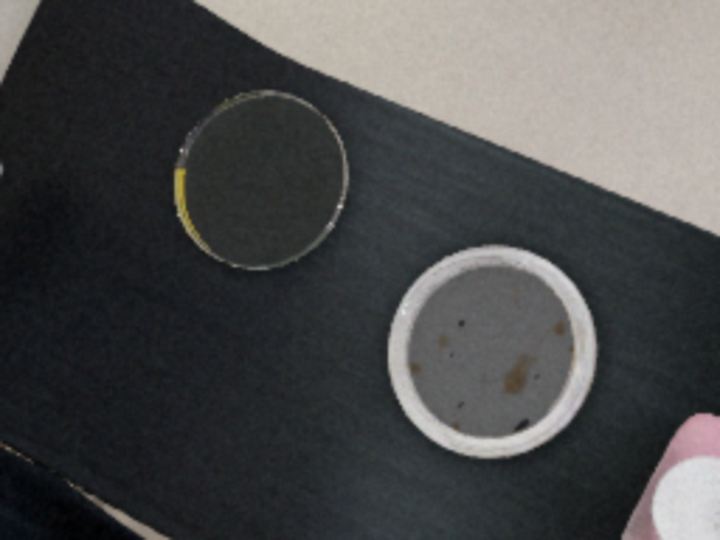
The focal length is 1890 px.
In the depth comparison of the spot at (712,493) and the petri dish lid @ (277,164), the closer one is the spot at (712,493).
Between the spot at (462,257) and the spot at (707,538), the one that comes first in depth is the spot at (707,538).
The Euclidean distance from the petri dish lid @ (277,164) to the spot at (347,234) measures 5.4 cm.
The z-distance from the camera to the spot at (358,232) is 95.1 cm.
